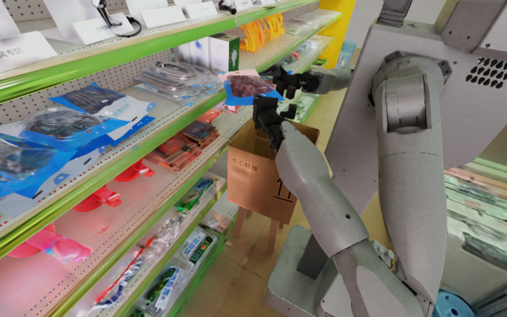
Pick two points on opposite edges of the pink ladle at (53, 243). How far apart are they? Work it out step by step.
True size ≈ 5.1 cm
Edges: (48, 254), (57, 236)
Size in the image = √((57 − 48)² + (254 − 236)²) = 20 px
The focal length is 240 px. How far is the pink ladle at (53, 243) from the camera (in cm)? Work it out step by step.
Distance from the camera = focal length × true size ÷ size in the image = 240 × 5.1 ÷ 20 = 61.2 cm
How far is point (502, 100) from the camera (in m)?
0.562
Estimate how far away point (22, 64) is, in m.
0.431
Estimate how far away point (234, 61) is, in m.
1.157
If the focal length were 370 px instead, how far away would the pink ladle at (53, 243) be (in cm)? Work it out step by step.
Distance from the camera = focal length × true size ÷ size in the image = 370 × 5.1 ÷ 20 = 94.3 cm
